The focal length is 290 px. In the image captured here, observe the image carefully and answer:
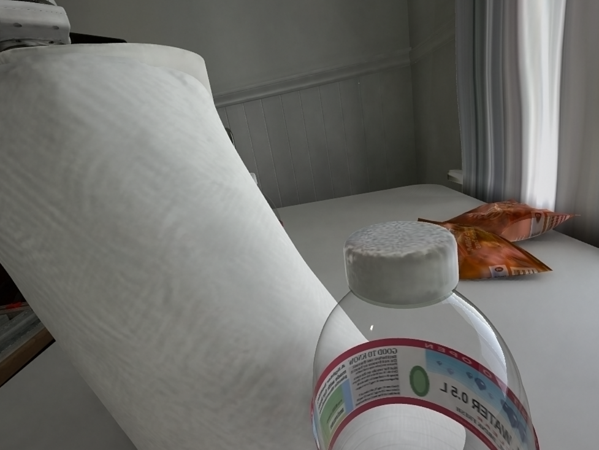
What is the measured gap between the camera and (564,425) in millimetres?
211

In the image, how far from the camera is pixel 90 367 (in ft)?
0.500

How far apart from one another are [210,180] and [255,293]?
0.198 ft

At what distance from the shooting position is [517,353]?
0.902 feet

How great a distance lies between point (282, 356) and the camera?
0.140 meters

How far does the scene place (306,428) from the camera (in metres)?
0.142

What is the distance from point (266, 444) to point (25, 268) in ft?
0.487

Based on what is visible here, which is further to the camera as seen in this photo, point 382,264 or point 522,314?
point 522,314

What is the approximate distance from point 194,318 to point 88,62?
0.127m

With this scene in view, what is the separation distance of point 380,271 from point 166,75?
0.153 metres

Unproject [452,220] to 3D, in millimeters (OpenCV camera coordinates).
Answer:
(297, -7, 586)

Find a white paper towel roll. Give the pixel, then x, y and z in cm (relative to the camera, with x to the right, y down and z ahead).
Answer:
[194,387], at (-5.1, 7.8, 13.7)

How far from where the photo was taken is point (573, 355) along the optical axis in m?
0.265

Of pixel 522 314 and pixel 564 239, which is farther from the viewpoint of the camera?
pixel 564 239

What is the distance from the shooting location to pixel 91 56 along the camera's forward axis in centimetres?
13.3

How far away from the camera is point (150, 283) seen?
0.433 feet

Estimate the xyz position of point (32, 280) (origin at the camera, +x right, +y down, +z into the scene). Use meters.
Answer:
(-0.136, 0.028, 0.142)

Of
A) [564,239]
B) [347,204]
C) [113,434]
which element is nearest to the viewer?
[113,434]
